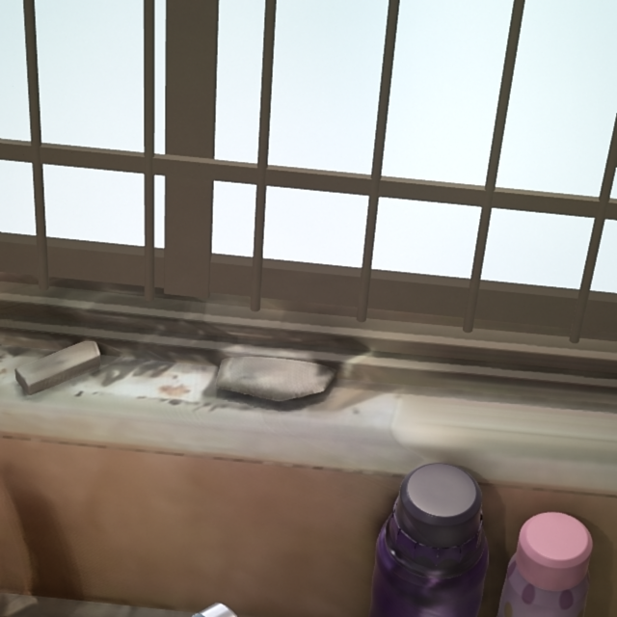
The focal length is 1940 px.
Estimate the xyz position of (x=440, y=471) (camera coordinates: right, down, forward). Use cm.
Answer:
(11.1, 13.7, 162.9)

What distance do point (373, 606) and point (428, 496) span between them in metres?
0.153

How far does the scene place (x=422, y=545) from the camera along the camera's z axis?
1612mm

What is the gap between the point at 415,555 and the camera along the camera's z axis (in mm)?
1623

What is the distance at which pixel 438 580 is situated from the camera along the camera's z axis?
1.631m

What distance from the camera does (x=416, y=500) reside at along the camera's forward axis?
1.605 metres

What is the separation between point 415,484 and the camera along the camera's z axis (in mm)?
1617

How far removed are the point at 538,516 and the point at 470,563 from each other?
73 mm

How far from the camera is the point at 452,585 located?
1.634m

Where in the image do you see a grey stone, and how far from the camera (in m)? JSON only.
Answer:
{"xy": [296, 380], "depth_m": 1.666}

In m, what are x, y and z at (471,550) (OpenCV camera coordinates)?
(0.138, 0.204, 1.632)

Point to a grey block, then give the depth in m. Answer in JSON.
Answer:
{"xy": [75, 357], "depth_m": 1.672}

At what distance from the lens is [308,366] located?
1677mm

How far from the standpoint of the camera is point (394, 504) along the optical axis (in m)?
1.642

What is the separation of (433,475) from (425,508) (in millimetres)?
37

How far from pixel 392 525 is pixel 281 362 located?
171 mm

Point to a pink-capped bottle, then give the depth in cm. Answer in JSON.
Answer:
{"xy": [557, 589], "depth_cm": 164.0}
